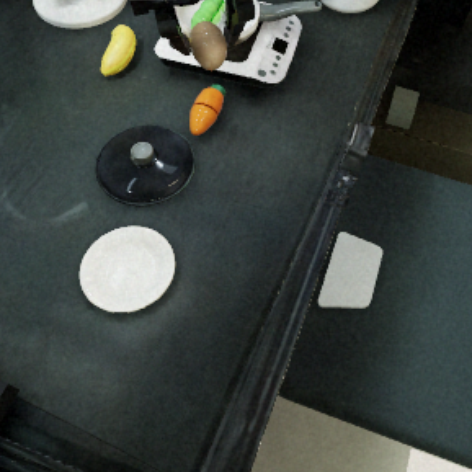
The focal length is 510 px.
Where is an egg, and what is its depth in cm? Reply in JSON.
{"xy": [206, 36], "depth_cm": 59.0}
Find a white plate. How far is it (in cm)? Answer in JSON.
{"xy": [138, 283], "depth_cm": 55.0}
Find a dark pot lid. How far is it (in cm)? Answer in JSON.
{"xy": [146, 178], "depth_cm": 60.8}
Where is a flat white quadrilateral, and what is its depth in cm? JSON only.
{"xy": [361, 275], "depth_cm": 80.3}
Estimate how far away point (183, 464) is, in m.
0.463
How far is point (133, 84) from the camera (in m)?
0.708
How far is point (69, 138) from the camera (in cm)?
65.4
